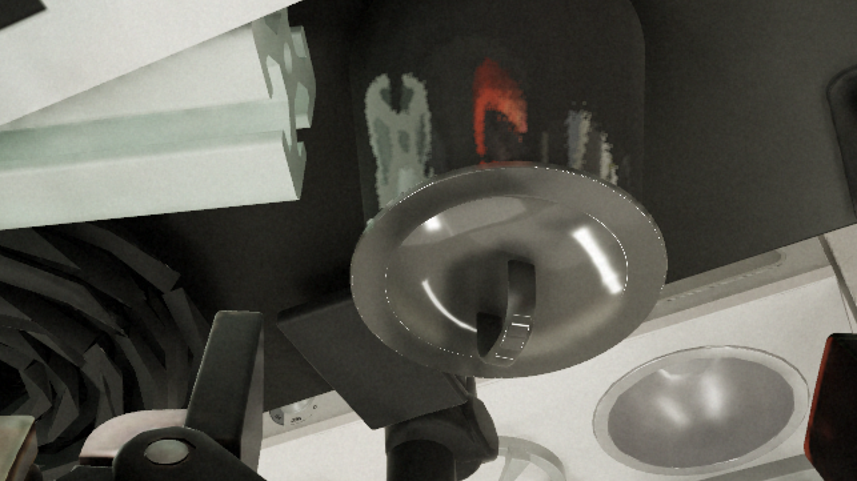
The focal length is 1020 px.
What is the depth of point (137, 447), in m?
0.111
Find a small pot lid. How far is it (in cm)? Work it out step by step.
Pixel: (483, 251)
Edge pixels: (350, 269), (667, 269)
Size in the image = 667 - 350 = 317 px
True size ≈ 5.4 cm
Depth = focal length × true size / size in the image = 1020 × 5.4 / 317 = 17.4 cm
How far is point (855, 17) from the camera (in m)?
0.217
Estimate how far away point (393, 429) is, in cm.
30.5
